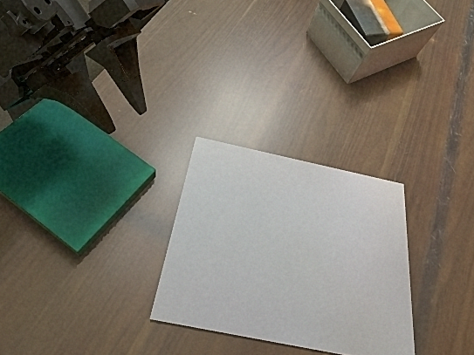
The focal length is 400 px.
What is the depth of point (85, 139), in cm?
45.8
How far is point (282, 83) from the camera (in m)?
0.582
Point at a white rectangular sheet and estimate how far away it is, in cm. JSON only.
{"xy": [284, 270], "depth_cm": 44.4}
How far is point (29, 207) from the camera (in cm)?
40.9
